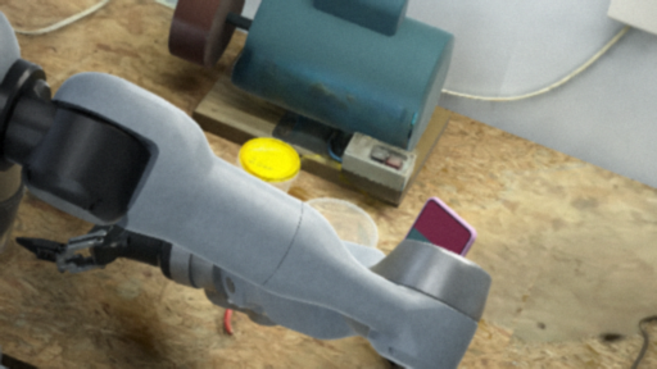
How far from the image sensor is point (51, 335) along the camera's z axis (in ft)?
7.565

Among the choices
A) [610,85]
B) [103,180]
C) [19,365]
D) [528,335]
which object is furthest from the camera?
[610,85]

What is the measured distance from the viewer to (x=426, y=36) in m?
2.537

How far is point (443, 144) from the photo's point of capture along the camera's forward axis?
2702 mm

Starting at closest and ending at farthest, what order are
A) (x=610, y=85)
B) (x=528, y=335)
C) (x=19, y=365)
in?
(x=19, y=365)
(x=528, y=335)
(x=610, y=85)

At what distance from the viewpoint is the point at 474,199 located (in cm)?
262.8

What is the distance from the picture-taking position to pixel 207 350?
7.657 feet

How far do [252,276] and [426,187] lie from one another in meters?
0.828

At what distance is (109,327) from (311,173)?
0.397 m

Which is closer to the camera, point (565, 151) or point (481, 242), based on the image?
point (481, 242)

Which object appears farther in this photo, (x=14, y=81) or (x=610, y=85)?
(x=610, y=85)

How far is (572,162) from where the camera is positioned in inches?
107.31

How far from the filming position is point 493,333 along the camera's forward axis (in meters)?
2.445

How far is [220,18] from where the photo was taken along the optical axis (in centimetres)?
259.2

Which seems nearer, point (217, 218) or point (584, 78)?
point (217, 218)

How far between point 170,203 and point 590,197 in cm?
102.1

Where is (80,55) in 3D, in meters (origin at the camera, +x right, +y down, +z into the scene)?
(-0.329, -0.171, 2.697)

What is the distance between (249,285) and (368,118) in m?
0.446

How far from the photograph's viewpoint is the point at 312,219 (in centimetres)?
183.0

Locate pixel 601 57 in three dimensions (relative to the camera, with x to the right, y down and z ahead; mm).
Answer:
(352, -165, 2627)

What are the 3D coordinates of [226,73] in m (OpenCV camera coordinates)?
(-0.135, -0.147, 2.688)

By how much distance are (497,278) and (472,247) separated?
0.058 m

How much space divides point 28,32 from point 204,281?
0.631m
